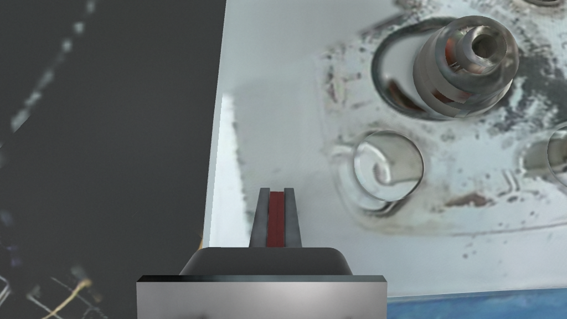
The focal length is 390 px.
1. need distance the spot at (473, 18) to the spot at (493, 226)
(Unit: cm) Digits only.
8.7
2. Compute the depth of the spot at (493, 226) in camera coordinates. (Unit: cm) Digits only.
16.7
3. Tell me the distance from the viewpoint to the spot at (450, 16). (Unit: cm) Digits only.
17.9
4. the camera and the spot at (473, 18) less than 40 cm apart? Return a boolean.
true
5. What's the depth of the spot at (521, 250) in this frame? (Unit: cm) Digits only.
16.8
6. Camera distance of the spot at (488, 5)? (Unit: cm) Digits only.
17.9
7. Can you estimate how far the spot at (450, 16) is from the spot at (488, 5)? (Unit: cm) Digits only.
1.8
8. How far is the spot at (510, 20) from me, looking through this camera? (Unit: cm) Digits only.
17.7
